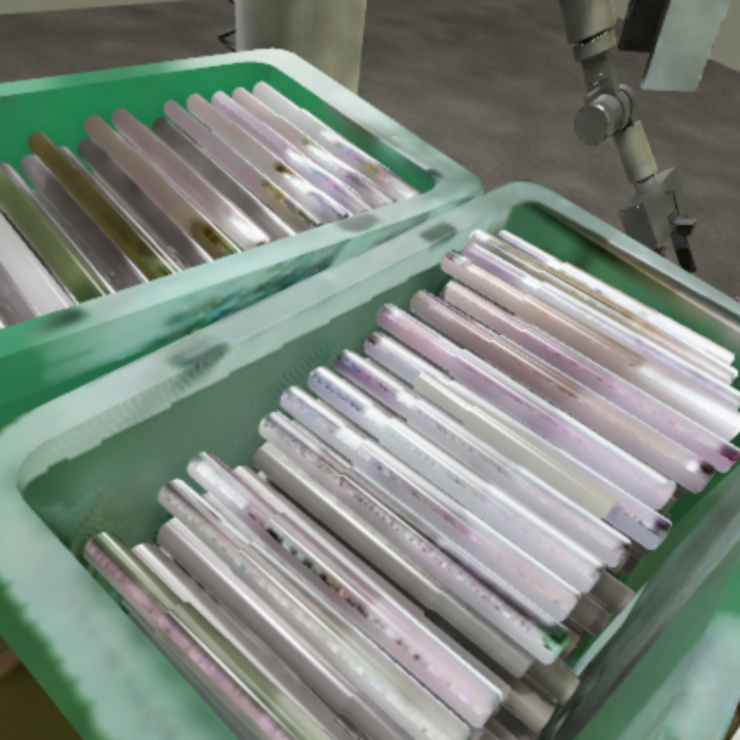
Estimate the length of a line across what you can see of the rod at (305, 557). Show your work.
Actual size ≈ 12.6 cm
Opposite edges: (190, 461), (491, 712)
Size in the image = sqrt((491 - 190)^2 + (712 - 461)^2) = 392 px
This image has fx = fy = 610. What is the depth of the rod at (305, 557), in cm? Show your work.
Depth = focal length * actual size / size in the image = 610 * 12.6 / 392 = 19.6 cm
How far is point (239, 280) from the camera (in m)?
0.237
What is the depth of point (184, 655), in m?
0.174
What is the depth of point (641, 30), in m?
0.292
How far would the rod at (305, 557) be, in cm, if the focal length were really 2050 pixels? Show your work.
Depth = focal length * actual size / size in the image = 2050 * 12.6 / 392 = 65.9 cm
